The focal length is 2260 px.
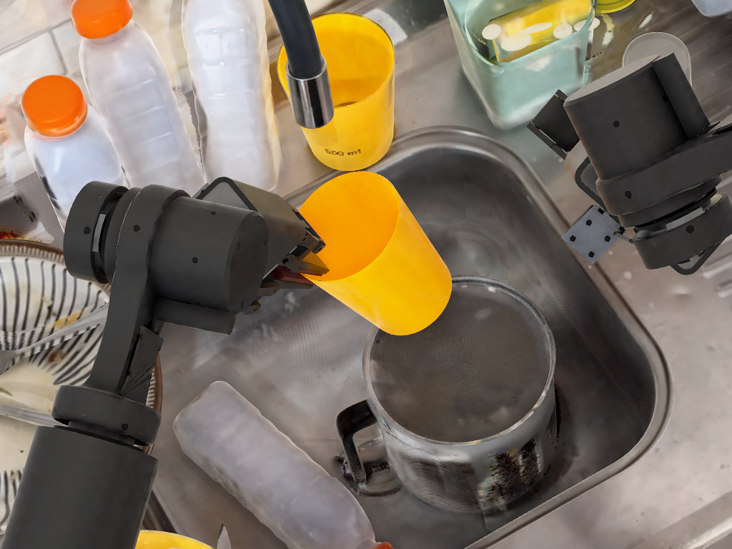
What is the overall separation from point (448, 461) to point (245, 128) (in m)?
0.30

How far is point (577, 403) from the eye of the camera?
182.8 centimetres

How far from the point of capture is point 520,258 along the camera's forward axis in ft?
6.18

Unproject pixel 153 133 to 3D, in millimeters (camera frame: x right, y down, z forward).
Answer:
(-162, -107, 1718)

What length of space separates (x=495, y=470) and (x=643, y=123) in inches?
23.11

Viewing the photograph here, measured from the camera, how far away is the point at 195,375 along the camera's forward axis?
1878 millimetres

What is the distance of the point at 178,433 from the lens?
179.7 centimetres

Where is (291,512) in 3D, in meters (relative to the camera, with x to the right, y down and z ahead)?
(-0.058, 0.183, 1.743)

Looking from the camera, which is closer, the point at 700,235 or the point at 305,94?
the point at 700,235

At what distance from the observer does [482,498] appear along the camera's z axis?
1.76 metres

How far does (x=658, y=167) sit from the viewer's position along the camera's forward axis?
118.9cm

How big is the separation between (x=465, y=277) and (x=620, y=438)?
0.621ft

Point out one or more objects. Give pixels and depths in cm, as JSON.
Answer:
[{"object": "translucent bottle", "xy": [284, 490], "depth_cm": 175.3}, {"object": "tap spout", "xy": [300, 61], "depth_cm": 137.3}, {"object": "orange-yellow plastic cup", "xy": [367, 276], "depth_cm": 160.3}]

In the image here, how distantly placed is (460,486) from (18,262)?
0.38m

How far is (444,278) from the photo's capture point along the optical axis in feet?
5.49

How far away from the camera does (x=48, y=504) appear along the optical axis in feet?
4.01

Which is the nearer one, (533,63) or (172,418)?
(533,63)
